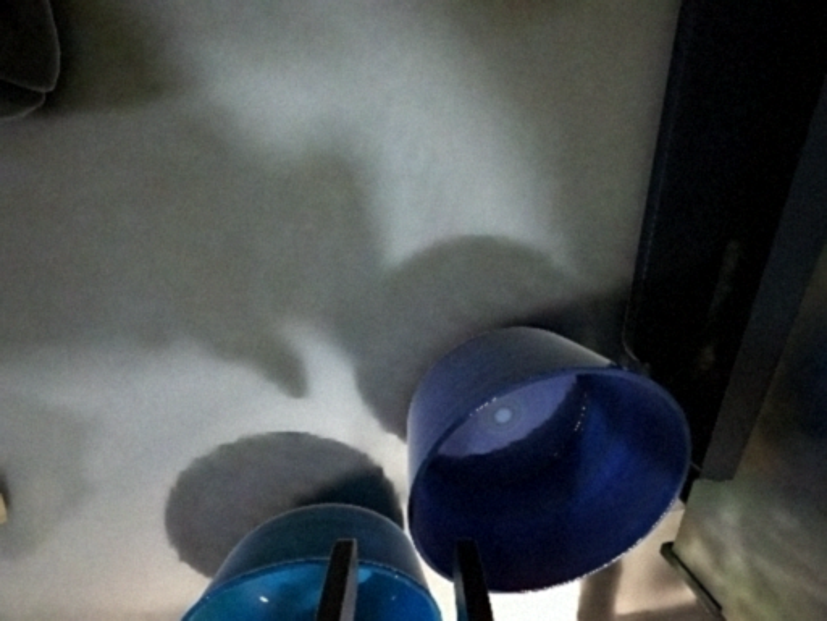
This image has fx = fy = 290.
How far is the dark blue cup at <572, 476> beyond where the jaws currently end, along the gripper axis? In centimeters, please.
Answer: The approach-axis offset between the TCP and the dark blue cup at <572, 476> is 5.0 cm.
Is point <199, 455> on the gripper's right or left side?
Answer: To center on point <199, 455>, the arm must translate left.
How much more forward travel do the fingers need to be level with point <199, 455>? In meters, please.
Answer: The axial distance from the jaws to point <199, 455> is 0.044 m.
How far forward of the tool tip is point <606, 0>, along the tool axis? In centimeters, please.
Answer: The forward distance from the fingertips along the gripper's pointing direction to point <606, 0> is 6.3 cm.
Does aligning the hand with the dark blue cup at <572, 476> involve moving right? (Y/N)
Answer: Y
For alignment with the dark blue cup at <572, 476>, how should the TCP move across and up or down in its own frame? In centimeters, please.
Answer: The in-plane displacement from the gripper axis to the dark blue cup at <572, 476> amounts to 8.5 cm to the right and 2.0 cm down.
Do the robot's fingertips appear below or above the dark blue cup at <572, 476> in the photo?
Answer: In the photo, the robot's fingertips are below the dark blue cup at <572, 476>.
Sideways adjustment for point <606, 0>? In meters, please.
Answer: The side offset from the fingertips to point <606, 0> works out to 0.070 m to the right.
